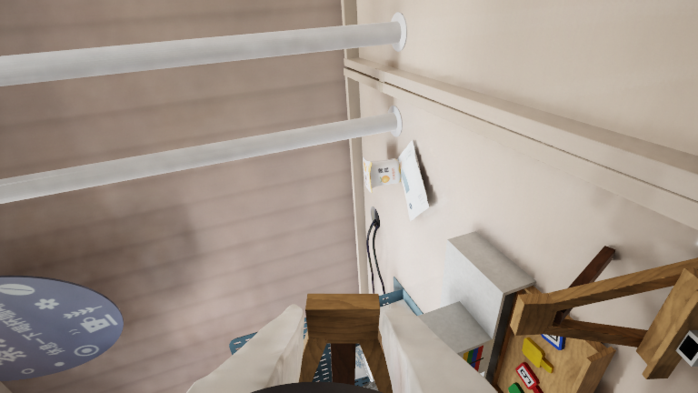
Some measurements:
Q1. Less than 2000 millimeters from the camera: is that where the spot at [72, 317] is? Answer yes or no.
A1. yes

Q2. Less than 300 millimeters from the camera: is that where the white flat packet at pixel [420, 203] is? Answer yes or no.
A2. no

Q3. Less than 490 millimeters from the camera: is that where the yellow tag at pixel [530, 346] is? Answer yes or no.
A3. yes

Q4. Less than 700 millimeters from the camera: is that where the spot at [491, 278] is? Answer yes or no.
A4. yes

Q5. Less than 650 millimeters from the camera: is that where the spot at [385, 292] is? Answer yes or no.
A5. no

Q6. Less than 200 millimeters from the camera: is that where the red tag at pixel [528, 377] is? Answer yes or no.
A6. no

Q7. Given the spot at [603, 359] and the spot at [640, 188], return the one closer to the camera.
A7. spot at [640, 188]

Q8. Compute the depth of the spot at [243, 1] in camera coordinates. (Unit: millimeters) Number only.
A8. 617

